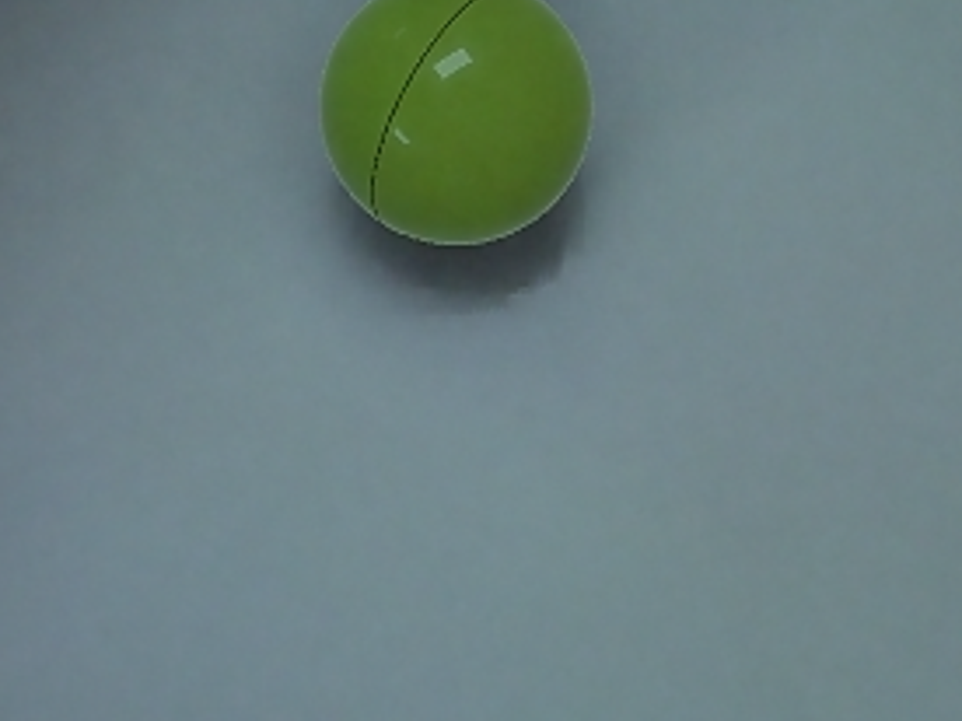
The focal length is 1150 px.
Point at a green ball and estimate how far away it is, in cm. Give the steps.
Pixel: (467, 54)
Endpoints: (360, 203), (552, 10)
Apparent span = sqrt((552 - 360)^2 + (203 - 10)^2) = 272 px
True span: about 3.3 cm
Distance from the camera = focal length * true span / apparent span = 1150 * 3.3 / 272 = 14.0 cm
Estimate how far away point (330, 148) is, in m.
0.14
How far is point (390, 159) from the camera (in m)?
0.13
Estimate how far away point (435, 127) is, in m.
0.13
